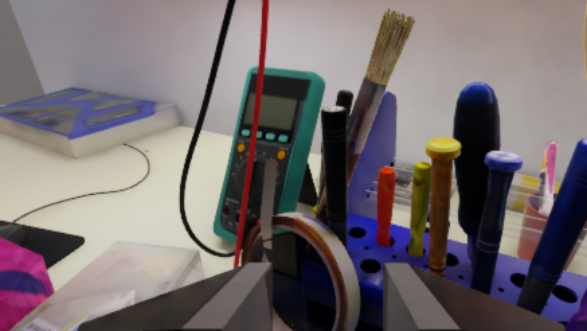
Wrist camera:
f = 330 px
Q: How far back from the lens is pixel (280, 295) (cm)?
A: ~22 cm.
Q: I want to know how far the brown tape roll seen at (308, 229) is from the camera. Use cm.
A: ~18 cm.
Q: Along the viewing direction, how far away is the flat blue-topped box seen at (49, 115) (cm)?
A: ~70 cm.
